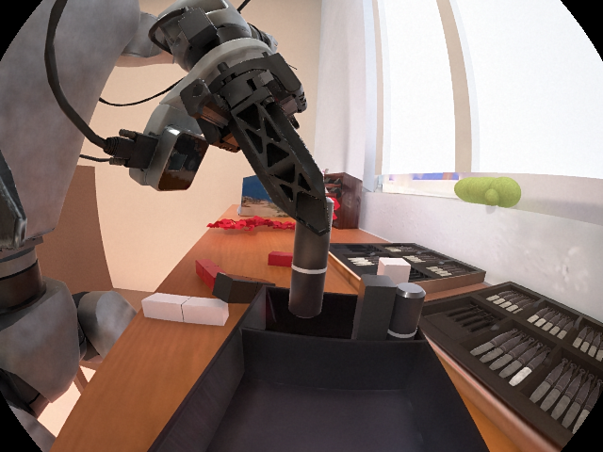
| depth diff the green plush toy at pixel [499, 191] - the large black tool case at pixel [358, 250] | -179 mm |
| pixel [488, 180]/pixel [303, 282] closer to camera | Pixel [303, 282] |
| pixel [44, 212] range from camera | 119 mm |
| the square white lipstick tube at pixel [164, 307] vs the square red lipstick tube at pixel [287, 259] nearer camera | The square white lipstick tube |
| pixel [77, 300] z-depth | 201 mm |
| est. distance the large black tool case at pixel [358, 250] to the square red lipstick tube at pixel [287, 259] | 168 mm |
